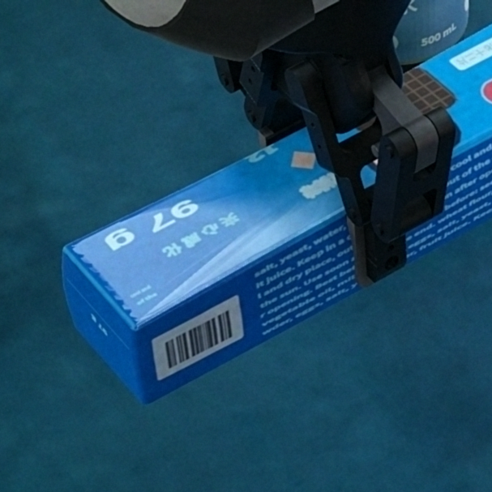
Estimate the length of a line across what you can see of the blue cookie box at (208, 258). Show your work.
Actual span ≈ 6.5 cm
Edge pixels: (175, 192), (253, 347)
Apparent span = √((253 - 175)² + (347 - 192)²) = 174 px
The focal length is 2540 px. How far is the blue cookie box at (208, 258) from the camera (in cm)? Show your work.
Depth = focal length · actual span / apparent span = 2540 · 6.5 / 174 = 94.9 cm
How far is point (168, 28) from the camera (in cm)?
69.9
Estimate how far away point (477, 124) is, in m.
0.97
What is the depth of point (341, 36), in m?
0.87
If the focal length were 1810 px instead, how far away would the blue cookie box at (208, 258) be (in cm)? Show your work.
Depth = focal length · actual span / apparent span = 1810 · 6.5 / 174 = 67.6 cm
